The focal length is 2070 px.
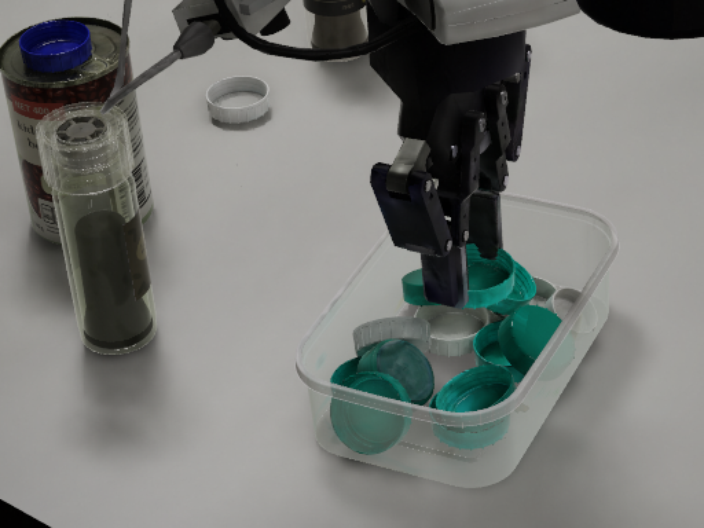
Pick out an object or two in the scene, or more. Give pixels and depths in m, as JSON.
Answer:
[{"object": "green cap", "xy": [494, 290], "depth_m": 1.008}, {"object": "dark blue cap", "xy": [72, 36], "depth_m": 1.170}, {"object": "white cap", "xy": [252, 103], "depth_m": 1.307}]

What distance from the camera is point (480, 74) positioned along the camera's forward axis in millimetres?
922

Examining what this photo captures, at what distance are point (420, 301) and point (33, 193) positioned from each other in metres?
0.243

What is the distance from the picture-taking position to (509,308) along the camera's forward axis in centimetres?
107.7

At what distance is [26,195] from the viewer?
119.7 centimetres

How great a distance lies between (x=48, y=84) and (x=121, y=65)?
0.624 feet

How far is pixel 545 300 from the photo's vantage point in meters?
1.111

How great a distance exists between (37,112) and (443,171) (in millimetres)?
284

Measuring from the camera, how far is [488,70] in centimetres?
92.4

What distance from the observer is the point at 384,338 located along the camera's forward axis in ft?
3.431

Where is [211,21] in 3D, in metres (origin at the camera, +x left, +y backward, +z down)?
(0.062, -0.907, -0.106)

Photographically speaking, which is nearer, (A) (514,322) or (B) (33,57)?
(A) (514,322)

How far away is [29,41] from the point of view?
1.163m

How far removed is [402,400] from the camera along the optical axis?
1004mm

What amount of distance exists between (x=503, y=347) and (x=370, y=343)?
6.8cm

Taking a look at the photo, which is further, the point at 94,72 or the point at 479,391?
the point at 94,72

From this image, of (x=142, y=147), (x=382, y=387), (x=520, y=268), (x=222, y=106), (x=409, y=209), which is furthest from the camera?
(x=222, y=106)

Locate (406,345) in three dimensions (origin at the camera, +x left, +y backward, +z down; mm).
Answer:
(-27, -1042, 41)
